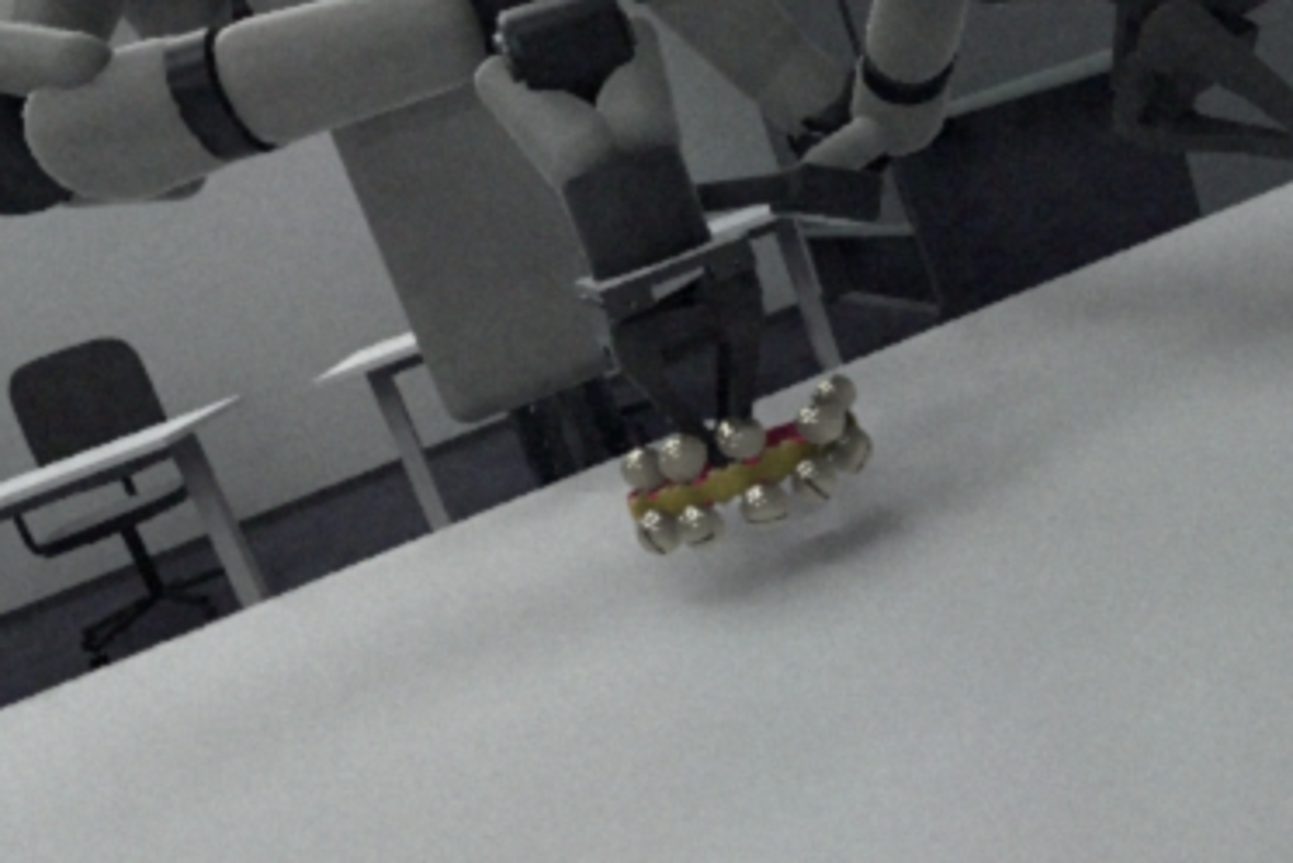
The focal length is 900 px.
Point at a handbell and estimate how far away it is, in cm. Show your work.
Pixel: (663, 511)
Opposite edges: (631, 514), (862, 429)
Size in pixels = sqrt((862 - 631)**2 + (514 - 429)**2) = 246 px
True size ~ 10.0 cm
Distance from the camera = focal length * true size / size in pixels = 900 * 10.0 / 246 = 36.6 cm
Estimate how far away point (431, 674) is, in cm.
38.7
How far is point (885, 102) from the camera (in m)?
0.64
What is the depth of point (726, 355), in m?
0.43
